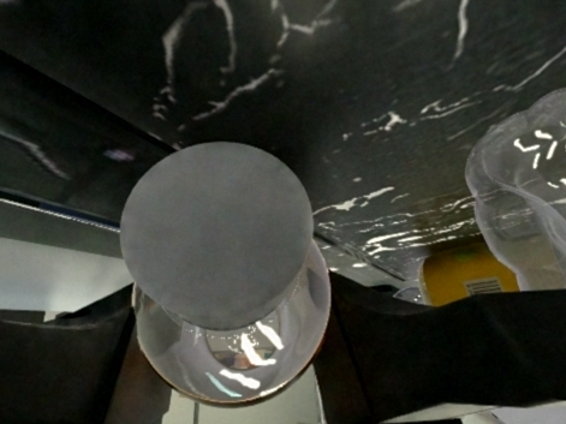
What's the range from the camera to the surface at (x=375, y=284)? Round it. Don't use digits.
Fourteen inches.
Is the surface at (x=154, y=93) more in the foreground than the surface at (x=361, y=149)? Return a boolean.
True
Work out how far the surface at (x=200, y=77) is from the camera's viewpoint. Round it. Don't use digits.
Two inches.
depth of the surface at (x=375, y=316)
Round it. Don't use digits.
Three inches.
